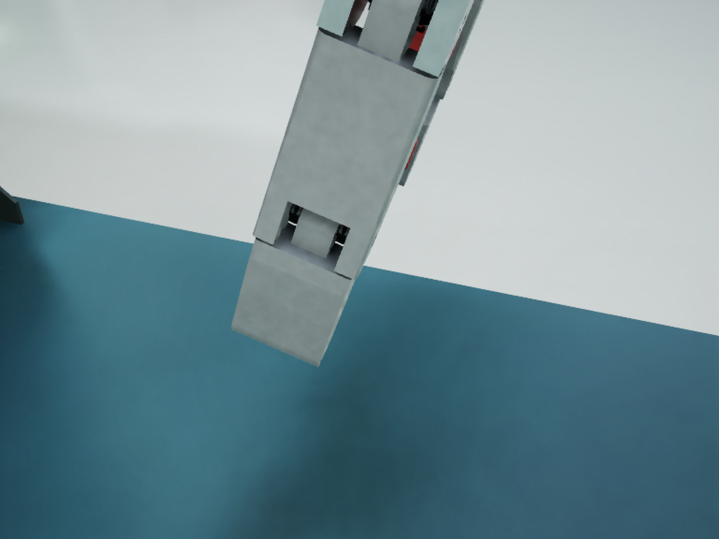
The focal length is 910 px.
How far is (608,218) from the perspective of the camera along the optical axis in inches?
80.72

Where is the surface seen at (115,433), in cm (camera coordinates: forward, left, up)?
(46.4, 12.4, -8.4)

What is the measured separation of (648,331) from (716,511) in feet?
0.423

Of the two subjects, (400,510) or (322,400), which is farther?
(322,400)

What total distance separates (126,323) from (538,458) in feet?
0.814

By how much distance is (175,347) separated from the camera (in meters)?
0.518

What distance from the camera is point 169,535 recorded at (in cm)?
41.4

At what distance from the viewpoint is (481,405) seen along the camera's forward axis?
48.0cm

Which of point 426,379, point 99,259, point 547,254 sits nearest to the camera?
point 426,379

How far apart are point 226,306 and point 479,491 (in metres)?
0.197

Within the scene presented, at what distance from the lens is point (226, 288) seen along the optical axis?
56.2 centimetres

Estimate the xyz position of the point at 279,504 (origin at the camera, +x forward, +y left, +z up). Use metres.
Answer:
(0.428, 0.037, -0.110)

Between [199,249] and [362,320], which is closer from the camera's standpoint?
[362,320]

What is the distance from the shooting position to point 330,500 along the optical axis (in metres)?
0.430

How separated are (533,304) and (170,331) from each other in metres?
0.215

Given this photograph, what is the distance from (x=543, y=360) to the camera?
508 mm

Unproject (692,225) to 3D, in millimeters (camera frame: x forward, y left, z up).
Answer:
(2025, -738, 97)

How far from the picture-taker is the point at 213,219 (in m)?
2.050

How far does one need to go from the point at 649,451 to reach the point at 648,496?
2.9 centimetres

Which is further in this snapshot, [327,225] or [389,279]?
[389,279]

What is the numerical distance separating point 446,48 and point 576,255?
174.1cm

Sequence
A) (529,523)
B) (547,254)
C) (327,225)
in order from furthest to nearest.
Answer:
(547,254) → (529,523) → (327,225)

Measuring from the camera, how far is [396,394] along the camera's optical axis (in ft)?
1.598
